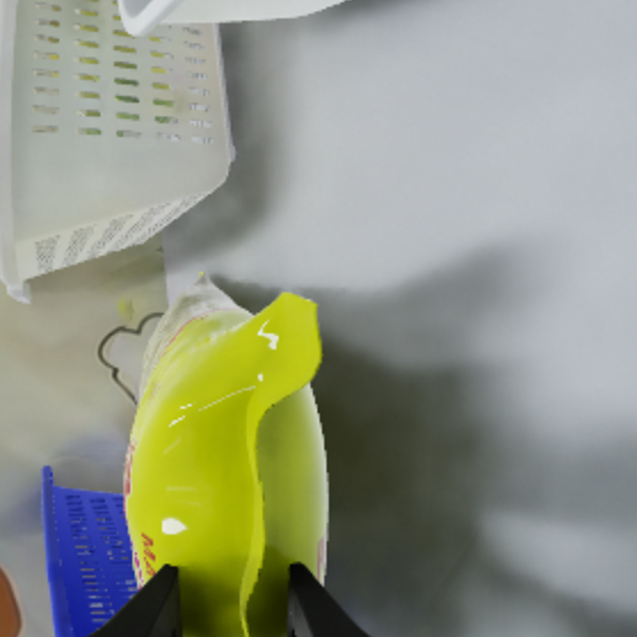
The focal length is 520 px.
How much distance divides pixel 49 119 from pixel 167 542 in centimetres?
14.3

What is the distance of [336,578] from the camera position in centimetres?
19.0

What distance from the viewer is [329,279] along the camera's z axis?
0.170 meters

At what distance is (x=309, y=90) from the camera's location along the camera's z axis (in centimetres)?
16.3

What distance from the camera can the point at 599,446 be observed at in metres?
0.091

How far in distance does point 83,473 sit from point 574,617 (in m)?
0.362

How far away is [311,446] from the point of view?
0.102m

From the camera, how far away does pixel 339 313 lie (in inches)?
6.62

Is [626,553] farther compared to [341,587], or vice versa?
[341,587]

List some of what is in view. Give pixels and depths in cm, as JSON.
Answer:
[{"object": "yellow pasta bag", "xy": [222, 434], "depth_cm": 8.8}, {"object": "white plastic basket", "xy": [151, 183], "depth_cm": 18.6}]

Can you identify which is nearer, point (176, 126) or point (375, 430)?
point (375, 430)

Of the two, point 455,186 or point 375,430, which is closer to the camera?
point 455,186

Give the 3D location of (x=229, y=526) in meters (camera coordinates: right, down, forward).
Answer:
(-0.015, 0.040, 0.092)

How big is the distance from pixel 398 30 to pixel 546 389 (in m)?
0.095

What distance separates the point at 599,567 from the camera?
0.091 meters

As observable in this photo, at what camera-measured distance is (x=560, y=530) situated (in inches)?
3.96

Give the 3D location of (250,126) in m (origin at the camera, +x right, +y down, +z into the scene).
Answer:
(-0.028, -0.081, 0.208)
